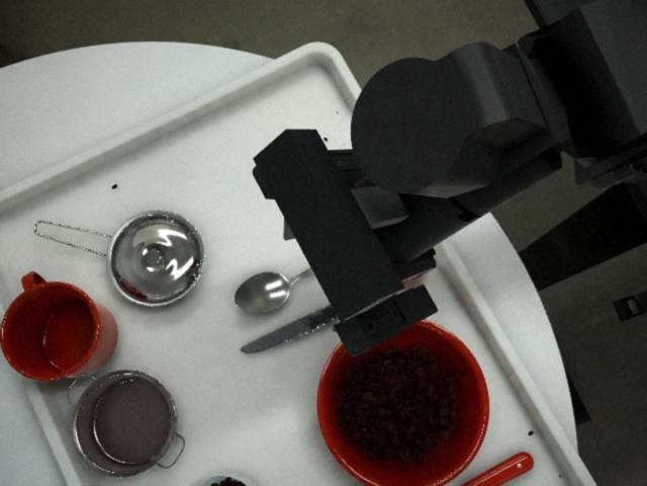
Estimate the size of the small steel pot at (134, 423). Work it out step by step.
Physical size ≈ 10.0 cm
Opposite edges: (72, 429), (177, 415)
Apparent size = √((177 − 72)² + (429 − 415)²) = 106 px
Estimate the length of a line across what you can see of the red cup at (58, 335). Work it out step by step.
Physical size ≈ 10.8 cm
Opposite edges: (6, 310), (109, 359)
Apparent size = √((109 − 6)² + (359 − 310)²) = 114 px
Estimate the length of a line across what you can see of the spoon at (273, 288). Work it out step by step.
Physical size ≈ 3.9 cm
Opposite edges: (272, 271), (276, 307)
Apparent size = √((276 − 272)² + (307 − 271)²) = 36 px
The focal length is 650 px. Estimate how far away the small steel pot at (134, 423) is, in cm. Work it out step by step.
Depth = focal length × physical size / apparent size = 650 × 10.0 / 106 = 61.3 cm
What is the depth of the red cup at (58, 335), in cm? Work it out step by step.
Depth = focal length × physical size / apparent size = 650 × 10.8 / 114 = 61.6 cm
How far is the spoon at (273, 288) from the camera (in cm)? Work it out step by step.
Depth = focal length × physical size / apparent size = 650 × 3.9 / 36 = 70.4 cm
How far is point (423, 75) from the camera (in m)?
0.27
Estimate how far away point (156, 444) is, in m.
0.65
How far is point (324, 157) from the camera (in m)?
0.31
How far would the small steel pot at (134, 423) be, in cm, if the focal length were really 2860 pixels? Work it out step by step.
Depth = focal length × physical size / apparent size = 2860 × 10.0 / 106 = 269.8 cm
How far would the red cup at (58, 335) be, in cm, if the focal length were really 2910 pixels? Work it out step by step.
Depth = focal length × physical size / apparent size = 2910 × 10.8 / 114 = 275.7 cm
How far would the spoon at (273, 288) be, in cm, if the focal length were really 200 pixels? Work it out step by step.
Depth = focal length × physical size / apparent size = 200 × 3.9 / 36 = 21.7 cm
